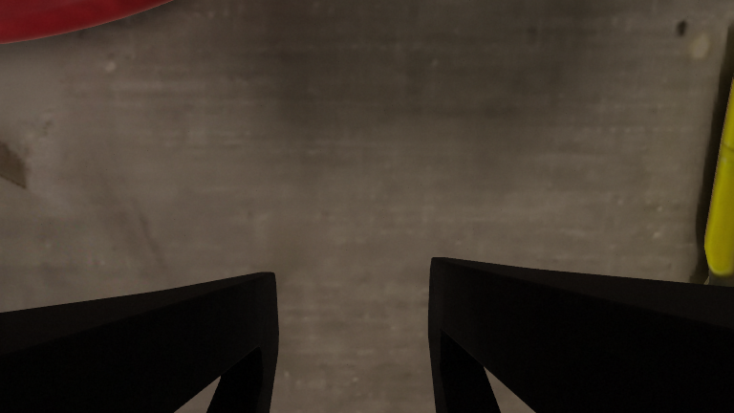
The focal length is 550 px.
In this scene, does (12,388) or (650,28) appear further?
(650,28)

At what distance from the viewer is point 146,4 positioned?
125 mm

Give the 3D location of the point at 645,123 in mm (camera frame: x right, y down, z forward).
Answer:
(75, -22, 150)

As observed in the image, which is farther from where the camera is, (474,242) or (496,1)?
(474,242)

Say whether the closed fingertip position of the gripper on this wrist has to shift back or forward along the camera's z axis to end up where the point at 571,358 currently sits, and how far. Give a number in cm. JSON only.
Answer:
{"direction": "back", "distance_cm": 6.0}

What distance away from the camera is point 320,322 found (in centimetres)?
16.9

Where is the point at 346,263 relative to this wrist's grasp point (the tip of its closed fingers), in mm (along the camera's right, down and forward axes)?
(-4, 0, 68)

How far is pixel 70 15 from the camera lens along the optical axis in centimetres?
12.2

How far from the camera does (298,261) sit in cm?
16.2

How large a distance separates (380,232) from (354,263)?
0.040 feet

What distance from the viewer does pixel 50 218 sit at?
15.8 centimetres

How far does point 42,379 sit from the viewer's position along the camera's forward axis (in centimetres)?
3.1

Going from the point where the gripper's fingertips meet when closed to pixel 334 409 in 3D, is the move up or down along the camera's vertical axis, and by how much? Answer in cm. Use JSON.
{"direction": "down", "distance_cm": 4.9}

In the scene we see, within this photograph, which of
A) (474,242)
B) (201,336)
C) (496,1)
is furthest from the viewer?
(474,242)

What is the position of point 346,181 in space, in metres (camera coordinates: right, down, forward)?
(-0.006, -0.007, 0.155)

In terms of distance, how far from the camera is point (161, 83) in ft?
0.479

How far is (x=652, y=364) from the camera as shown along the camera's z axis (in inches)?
1.01

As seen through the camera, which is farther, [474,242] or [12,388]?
[474,242]

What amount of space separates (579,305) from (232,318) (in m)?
0.044

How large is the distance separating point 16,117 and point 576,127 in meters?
0.151

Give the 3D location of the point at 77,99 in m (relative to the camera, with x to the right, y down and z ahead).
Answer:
(-0.077, -0.028, 0.147)

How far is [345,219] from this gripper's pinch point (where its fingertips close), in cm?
6.5

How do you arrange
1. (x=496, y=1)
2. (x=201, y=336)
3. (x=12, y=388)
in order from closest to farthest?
(x=12, y=388), (x=201, y=336), (x=496, y=1)

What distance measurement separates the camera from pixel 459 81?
5.76 inches

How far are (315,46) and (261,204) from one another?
0.046m
